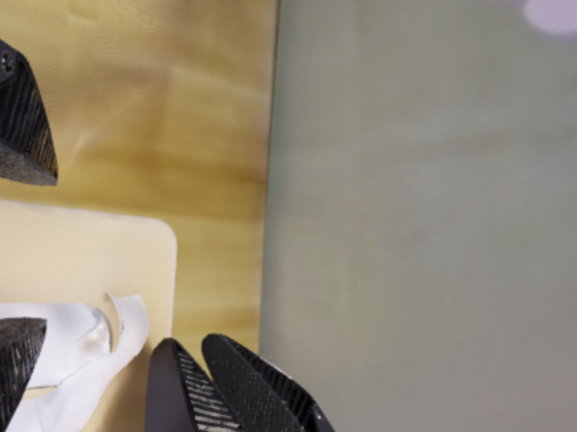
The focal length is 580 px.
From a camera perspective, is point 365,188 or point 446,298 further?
point 365,188

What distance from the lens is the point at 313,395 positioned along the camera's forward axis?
46.7 centimetres

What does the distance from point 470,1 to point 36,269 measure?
30.7 cm

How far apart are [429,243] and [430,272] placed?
0.066ft

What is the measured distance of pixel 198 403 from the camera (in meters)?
0.20

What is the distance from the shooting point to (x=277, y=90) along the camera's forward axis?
550 mm

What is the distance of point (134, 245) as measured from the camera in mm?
235

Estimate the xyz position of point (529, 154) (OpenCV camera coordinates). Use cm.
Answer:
(14.0, -3.6, 35.3)

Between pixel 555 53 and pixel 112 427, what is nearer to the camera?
pixel 112 427

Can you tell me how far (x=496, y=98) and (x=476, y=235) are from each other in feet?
0.28

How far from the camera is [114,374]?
224 millimetres

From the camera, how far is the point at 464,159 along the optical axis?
38.8 centimetres

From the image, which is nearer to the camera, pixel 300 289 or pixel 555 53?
pixel 555 53

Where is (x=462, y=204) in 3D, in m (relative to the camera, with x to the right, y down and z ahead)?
(0.113, -0.007, 0.389)

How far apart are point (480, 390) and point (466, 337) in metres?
0.03

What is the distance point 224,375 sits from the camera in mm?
247

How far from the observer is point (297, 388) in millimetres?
256

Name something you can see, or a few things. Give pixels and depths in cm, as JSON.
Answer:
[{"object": "white tissue", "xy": [81, 394], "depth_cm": 21.3}]
